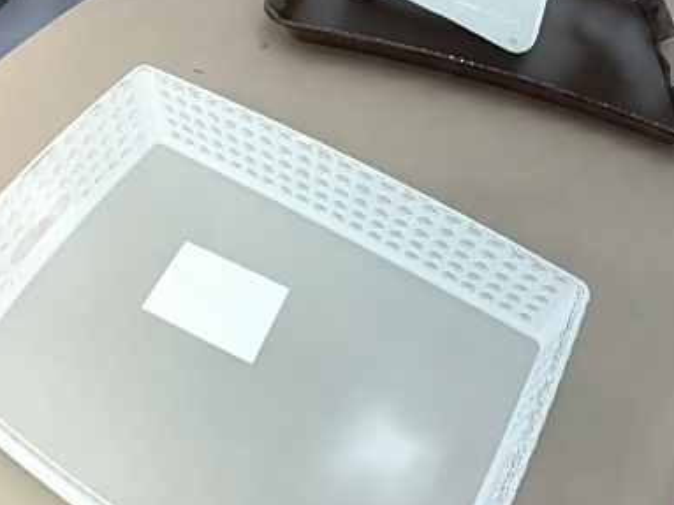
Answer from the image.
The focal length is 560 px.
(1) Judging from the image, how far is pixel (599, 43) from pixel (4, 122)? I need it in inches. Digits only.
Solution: 20.5
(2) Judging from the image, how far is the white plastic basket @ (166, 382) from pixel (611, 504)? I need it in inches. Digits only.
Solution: 9.4
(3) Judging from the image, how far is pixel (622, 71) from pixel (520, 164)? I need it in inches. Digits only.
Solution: 7.6
